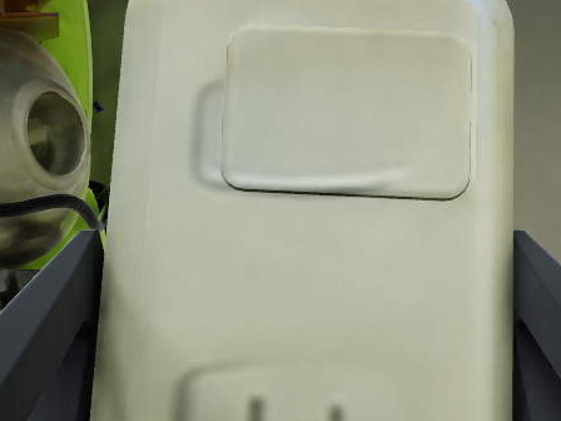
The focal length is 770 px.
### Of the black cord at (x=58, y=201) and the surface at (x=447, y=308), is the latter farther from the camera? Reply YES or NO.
NO

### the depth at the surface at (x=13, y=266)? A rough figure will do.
approximately 33 cm

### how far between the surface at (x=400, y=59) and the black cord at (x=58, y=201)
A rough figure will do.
approximately 22 cm

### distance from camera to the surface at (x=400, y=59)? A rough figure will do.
approximately 12 cm

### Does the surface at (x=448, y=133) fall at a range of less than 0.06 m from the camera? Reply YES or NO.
NO

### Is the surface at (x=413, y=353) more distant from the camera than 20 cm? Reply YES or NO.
NO

